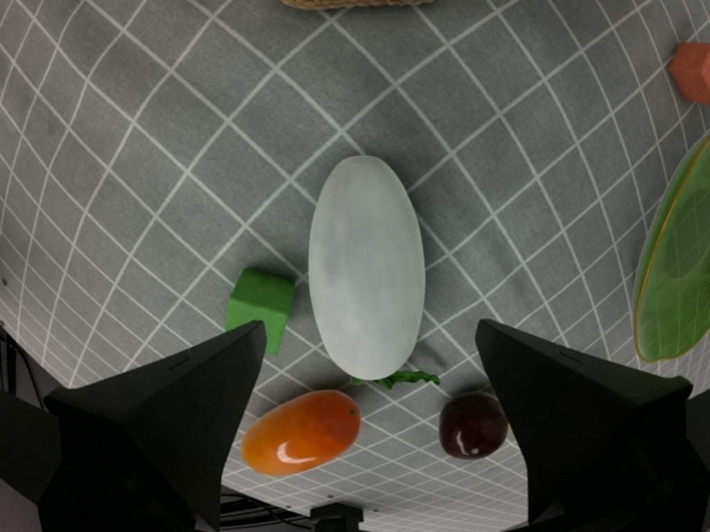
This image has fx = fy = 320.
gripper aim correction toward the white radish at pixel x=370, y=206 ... Left by 0 mm / up by 38 mm.
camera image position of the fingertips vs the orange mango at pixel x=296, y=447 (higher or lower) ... Higher.
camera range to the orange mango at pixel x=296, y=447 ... 200 mm.
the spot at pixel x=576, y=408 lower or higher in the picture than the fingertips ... Lower.
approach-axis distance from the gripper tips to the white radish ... 29 mm.
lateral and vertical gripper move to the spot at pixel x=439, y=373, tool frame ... Right by 63 mm / down by 114 mm.
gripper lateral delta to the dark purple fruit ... Right by 89 mm.
